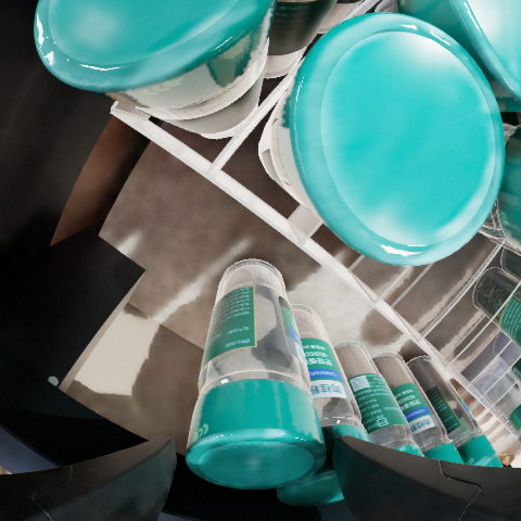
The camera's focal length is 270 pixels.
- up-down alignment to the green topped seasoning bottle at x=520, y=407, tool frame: Down by 0.106 m
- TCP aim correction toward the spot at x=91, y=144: Left by 0.074 m / up by 0.110 m
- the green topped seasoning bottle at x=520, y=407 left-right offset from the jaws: Right by 0.300 m
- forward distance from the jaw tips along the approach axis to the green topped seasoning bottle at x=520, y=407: 0.094 m
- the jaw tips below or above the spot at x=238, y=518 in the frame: Above
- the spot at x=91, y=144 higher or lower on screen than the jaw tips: Higher
